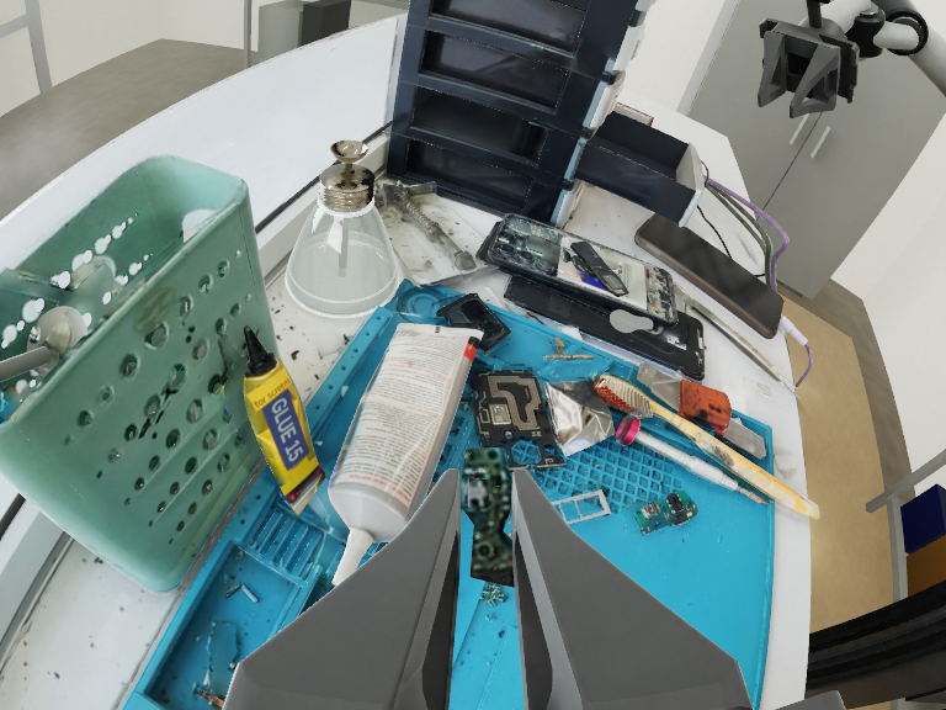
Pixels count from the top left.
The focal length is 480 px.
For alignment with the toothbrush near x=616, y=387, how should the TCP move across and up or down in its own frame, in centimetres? The gripper should go 8.5 centimetres to the right and 7.3 centimetres down.
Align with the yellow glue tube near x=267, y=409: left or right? I'm going with left.
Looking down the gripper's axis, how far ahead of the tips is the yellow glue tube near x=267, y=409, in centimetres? About 7.3 centimetres.
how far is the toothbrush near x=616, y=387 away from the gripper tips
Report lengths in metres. The toothbrush near x=616, y=387 is 0.201 metres away.
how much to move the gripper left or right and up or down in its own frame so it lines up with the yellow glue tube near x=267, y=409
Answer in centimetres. The sideways and vertical offset from the gripper's axis to the yellow glue tube near x=267, y=409 is 9.3 centimetres to the left and 2.9 centimetres down.
